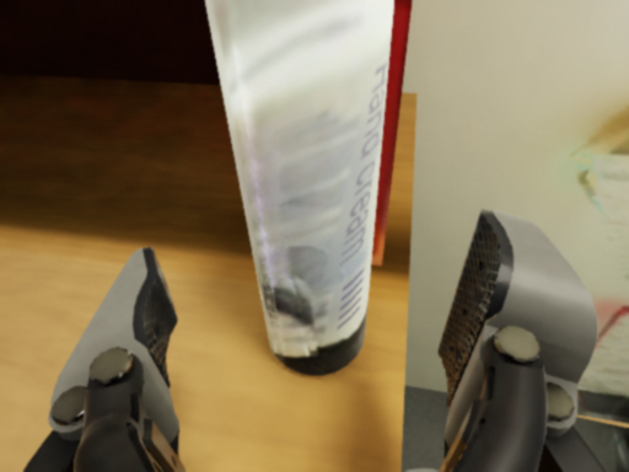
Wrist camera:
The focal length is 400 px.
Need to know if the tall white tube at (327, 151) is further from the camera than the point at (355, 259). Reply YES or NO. NO
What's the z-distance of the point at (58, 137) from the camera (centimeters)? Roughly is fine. 42 centimeters
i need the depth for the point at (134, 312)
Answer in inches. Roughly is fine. 4 inches
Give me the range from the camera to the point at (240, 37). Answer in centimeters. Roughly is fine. 10 centimeters
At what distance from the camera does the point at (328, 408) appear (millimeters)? 197 millimeters
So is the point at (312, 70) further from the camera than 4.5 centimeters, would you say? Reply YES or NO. YES
